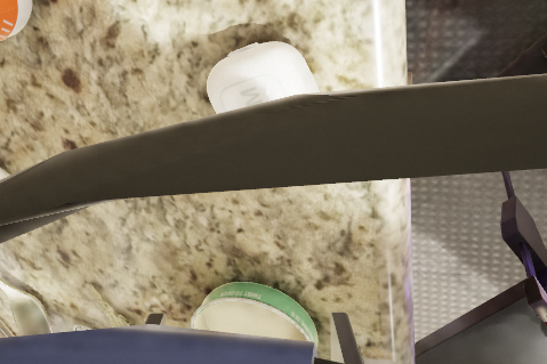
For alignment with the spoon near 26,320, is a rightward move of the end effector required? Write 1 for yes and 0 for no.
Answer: 0
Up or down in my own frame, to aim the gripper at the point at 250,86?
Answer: Up
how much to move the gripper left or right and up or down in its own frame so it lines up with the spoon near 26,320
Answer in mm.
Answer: Left by 159 mm, then down by 77 mm
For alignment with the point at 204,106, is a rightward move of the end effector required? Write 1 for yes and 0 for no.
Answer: 0
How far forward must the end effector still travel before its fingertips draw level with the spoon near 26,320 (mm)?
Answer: About 147 mm
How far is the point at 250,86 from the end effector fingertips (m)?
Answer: About 0.095 m
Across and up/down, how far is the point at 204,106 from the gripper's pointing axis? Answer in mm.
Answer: Left by 22 mm, then up by 82 mm
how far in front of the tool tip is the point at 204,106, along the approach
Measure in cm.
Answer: About 4.9 cm
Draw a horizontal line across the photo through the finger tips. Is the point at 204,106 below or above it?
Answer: Above
